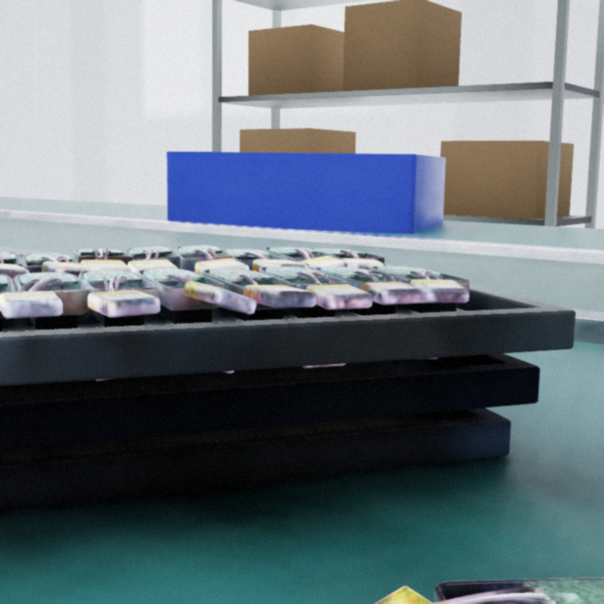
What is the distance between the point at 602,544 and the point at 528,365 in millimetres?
71

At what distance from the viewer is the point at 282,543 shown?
222 millimetres

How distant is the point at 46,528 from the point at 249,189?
1.20 metres

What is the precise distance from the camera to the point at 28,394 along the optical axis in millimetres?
267

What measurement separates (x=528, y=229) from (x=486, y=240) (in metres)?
0.29

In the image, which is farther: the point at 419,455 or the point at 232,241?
the point at 232,241

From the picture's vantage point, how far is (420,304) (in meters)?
0.30

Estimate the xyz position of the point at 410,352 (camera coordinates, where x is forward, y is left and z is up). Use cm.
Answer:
(24.8, -3.1, -1.4)

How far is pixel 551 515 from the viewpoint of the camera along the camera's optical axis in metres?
0.24

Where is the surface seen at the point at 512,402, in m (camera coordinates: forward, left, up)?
(0.278, -0.067, -0.032)

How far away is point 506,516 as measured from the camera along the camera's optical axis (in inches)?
9.55

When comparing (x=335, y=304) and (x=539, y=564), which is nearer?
(x=539, y=564)

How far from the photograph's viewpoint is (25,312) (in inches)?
9.10

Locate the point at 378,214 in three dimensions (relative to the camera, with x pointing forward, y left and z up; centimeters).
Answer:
(134.1, -11.8, 13.5)

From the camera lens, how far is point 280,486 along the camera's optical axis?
0.861ft

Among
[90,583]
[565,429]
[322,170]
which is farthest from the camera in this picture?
[322,170]

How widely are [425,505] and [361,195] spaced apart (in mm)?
1119

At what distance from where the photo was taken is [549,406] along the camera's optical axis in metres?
0.36

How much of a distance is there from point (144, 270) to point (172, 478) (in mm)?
83

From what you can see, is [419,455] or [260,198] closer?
[419,455]

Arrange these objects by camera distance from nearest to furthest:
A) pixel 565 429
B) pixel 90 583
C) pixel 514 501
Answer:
pixel 90 583 < pixel 514 501 < pixel 565 429

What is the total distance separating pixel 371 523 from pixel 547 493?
0.196 feet

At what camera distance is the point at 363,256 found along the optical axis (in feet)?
1.23
